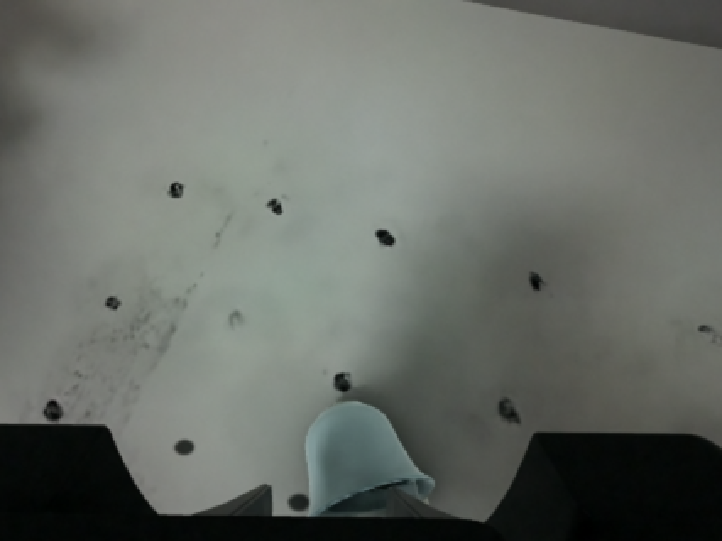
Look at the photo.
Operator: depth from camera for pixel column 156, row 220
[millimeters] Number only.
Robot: 277
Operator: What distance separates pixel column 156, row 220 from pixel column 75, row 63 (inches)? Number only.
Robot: 6.0
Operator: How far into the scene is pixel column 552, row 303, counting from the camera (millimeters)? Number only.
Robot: 251
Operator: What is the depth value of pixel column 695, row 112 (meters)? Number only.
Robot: 0.292
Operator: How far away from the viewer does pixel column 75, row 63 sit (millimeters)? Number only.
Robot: 327
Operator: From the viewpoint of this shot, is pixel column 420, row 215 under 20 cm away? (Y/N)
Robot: N
